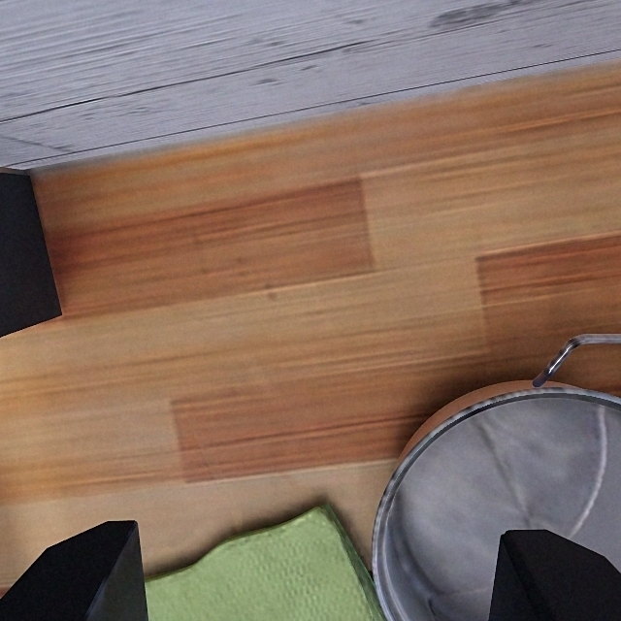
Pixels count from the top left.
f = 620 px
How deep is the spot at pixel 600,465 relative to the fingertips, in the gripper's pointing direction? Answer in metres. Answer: 0.092 m
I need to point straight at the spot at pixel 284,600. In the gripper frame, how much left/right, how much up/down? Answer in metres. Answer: 0.009 m left, 0.092 m down
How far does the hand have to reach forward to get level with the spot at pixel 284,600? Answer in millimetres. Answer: 84 mm
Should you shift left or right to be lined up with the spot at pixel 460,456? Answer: Right
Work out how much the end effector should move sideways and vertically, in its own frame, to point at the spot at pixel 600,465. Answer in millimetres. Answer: 89 mm right, 44 mm down
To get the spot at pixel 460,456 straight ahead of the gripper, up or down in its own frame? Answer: Down
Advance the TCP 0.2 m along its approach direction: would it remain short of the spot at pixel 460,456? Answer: No
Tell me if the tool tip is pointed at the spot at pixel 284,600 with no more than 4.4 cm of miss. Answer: No
